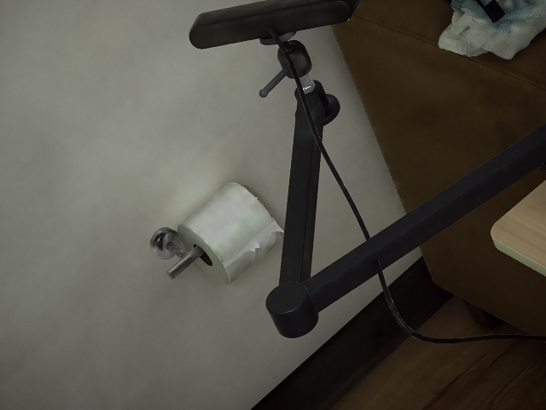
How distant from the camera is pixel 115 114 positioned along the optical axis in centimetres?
293.4

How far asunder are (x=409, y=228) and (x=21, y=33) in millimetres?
1127

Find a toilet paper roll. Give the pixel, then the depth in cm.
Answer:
[217,227], 300.0 cm

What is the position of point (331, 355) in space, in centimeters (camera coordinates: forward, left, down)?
(336.9, -9.9, 25.4)

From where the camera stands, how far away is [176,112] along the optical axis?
3003 millimetres

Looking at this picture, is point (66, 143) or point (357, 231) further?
point (357, 231)

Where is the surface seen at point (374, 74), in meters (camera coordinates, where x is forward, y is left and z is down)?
(3.064, -0.157, -0.200)

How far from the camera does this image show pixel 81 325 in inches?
119.22

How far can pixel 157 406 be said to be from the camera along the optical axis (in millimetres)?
3180

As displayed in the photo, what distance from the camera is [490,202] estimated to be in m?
3.039

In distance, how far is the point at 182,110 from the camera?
3010 millimetres

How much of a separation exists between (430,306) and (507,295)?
11.51 inches

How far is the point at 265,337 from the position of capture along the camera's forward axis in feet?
10.756

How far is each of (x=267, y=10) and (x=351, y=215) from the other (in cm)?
139.4

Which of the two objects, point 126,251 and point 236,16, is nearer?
point 236,16

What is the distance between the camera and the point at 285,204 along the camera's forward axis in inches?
126.20

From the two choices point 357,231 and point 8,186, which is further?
point 357,231

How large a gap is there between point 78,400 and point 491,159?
4.557ft
